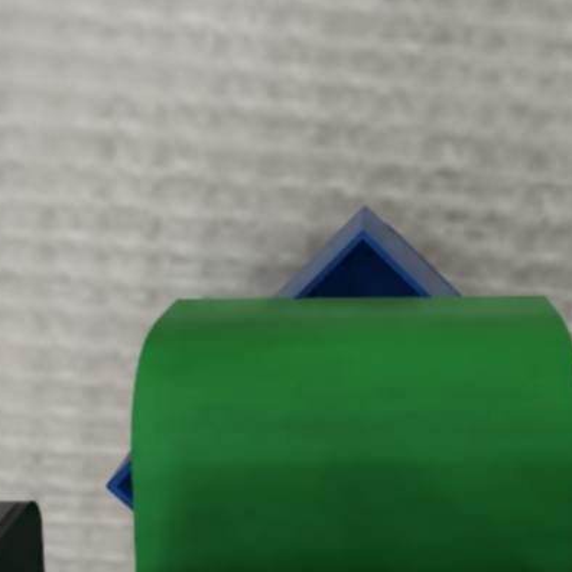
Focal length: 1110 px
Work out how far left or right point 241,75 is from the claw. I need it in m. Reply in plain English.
The TCP must translate sideways to align with point 241,75, by 0.029 m to the left.
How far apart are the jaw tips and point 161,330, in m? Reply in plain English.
From the end effector fingertips to point 161,330 it is 0.046 m.
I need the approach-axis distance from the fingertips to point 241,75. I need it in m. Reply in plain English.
Along the gripper's pointing direction, point 241,75 lies ahead of the fingertips by 0.101 m.
